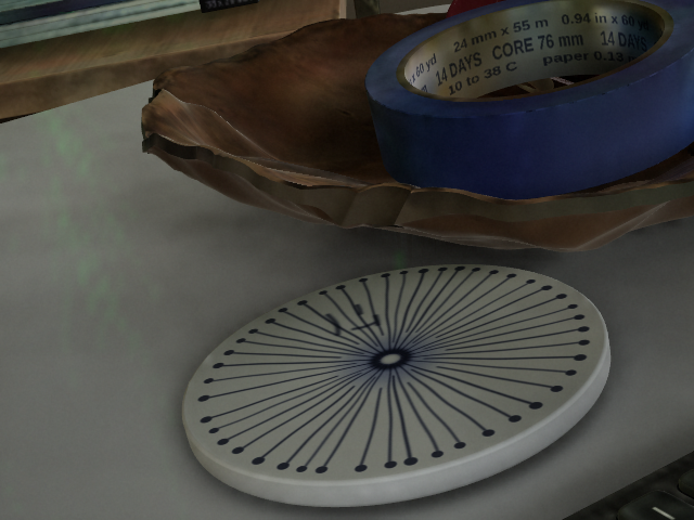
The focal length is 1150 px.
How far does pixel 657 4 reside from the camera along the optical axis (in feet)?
1.074

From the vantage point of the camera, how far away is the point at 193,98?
1.316 ft

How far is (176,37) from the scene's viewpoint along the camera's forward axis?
76.2 centimetres

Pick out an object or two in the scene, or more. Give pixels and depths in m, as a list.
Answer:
- white round coaster (486,353): 0.272 m

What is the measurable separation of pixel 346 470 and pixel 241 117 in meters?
0.193

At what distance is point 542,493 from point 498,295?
0.078 m

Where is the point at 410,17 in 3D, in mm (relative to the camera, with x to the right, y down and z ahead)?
(25, -95, 452)

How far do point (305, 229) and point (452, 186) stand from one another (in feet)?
0.346

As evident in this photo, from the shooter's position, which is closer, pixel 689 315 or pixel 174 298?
pixel 689 315

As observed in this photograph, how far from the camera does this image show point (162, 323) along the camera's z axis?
1.144 feet

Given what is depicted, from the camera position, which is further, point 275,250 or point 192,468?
point 275,250

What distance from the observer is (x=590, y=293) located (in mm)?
308

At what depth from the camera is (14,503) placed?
27.0 cm

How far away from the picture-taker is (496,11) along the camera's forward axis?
1.169 feet

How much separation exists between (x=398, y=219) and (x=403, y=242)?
0.366 feet

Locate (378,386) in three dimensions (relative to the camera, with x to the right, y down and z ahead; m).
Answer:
(0.007, 0.029, 0.269)

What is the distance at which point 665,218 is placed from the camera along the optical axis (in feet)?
0.997

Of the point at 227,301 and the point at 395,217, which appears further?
the point at 227,301
